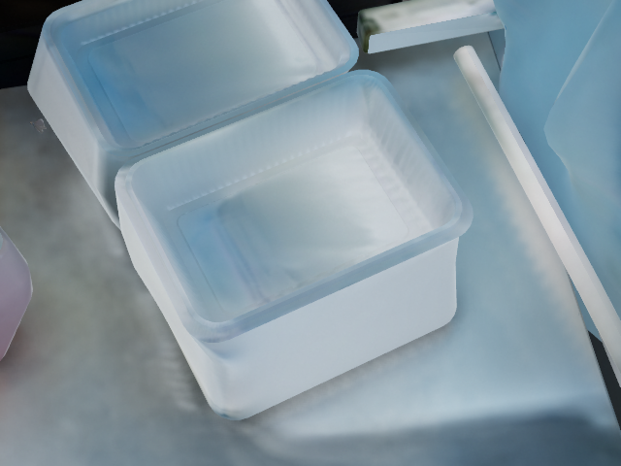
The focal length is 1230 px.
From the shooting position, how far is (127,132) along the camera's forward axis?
76.2 centimetres

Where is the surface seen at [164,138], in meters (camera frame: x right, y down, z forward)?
(-0.087, -0.056, 0.733)

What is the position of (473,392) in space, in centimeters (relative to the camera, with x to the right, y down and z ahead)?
(10.7, 10.5, 80.6)

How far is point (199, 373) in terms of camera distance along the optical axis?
0.761 metres

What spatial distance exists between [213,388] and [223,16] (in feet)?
0.811

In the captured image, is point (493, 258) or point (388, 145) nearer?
point (388, 145)

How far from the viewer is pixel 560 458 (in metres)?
0.785

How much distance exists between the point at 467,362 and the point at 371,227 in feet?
0.440

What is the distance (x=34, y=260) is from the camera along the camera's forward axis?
84.8 centimetres

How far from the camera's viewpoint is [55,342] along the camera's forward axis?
2.685ft

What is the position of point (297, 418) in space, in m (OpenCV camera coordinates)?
(-0.008, 0.120, 0.795)

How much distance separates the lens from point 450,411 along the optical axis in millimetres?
800

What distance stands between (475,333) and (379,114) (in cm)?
17.1

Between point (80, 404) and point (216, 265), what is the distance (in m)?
0.149

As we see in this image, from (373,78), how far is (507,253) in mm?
181

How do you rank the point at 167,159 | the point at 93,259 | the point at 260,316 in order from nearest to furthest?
1. the point at 260,316
2. the point at 167,159
3. the point at 93,259

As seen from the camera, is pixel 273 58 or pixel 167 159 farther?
pixel 273 58

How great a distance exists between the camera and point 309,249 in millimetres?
734

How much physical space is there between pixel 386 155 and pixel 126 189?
16.4 cm

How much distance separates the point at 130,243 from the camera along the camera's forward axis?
2.426 ft

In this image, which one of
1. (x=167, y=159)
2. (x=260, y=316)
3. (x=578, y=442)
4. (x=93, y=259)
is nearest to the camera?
(x=260, y=316)

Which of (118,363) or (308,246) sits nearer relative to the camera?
(308,246)

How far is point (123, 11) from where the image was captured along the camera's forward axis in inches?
31.49
